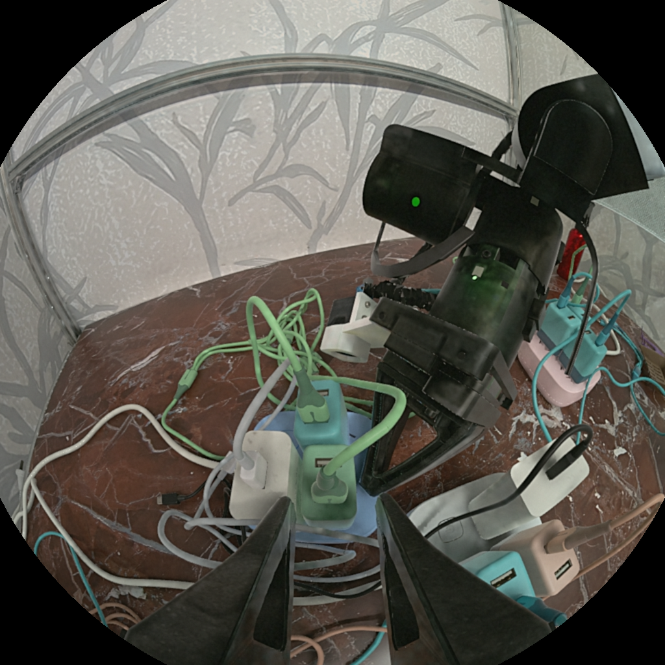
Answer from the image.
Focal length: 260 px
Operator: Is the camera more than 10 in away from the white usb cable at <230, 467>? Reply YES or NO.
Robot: NO
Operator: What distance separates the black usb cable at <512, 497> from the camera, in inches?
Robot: 2.8 in
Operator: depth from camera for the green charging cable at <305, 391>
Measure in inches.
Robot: 4.4 in
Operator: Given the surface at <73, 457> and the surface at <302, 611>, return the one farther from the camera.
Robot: the surface at <73, 457>
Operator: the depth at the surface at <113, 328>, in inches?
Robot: 13.7 in
